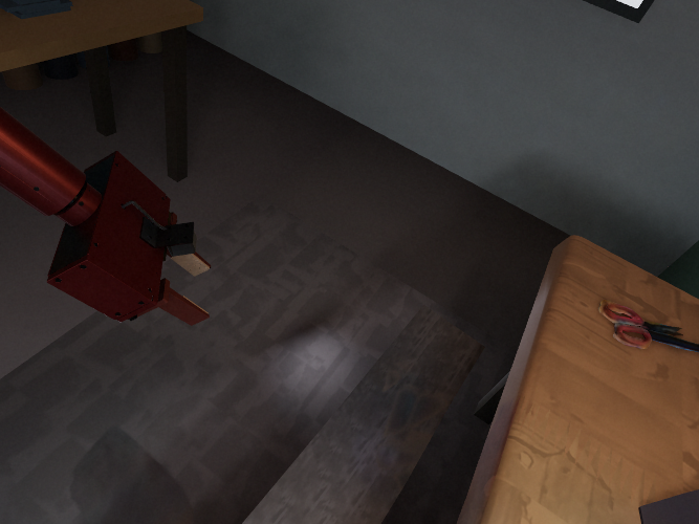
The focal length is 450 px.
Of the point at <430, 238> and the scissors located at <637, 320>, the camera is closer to the scissors located at <637, 320>.
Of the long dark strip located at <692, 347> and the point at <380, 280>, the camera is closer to the long dark strip located at <692, 347>.
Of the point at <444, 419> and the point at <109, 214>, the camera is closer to the point at <109, 214>.
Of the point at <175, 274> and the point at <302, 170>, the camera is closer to the point at <175, 274>.
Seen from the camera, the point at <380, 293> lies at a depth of 1.87 m.
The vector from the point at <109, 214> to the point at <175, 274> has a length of 1.38 m.
